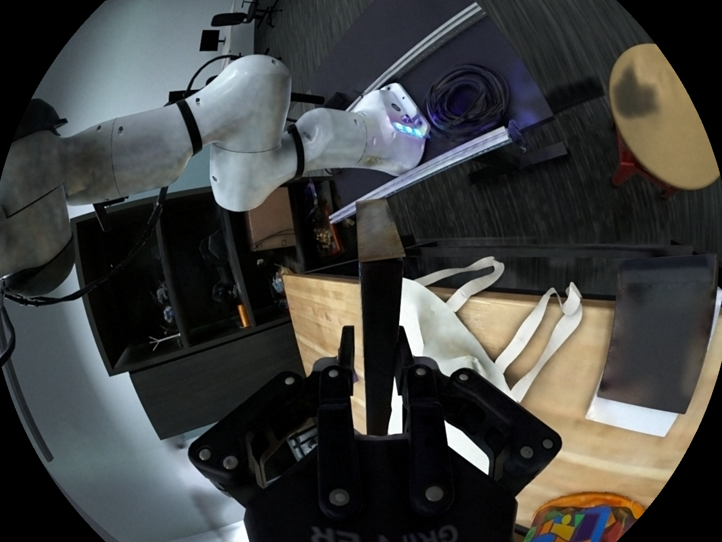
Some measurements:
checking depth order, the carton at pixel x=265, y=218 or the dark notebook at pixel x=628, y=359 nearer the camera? the dark notebook
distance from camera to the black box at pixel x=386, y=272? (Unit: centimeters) about 11.0 centimeters
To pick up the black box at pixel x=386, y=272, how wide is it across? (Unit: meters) about 0.018 meters
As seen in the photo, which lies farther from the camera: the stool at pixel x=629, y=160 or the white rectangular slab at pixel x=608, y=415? the stool
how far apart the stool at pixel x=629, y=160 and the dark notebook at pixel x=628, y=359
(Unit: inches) about 22.4 inches
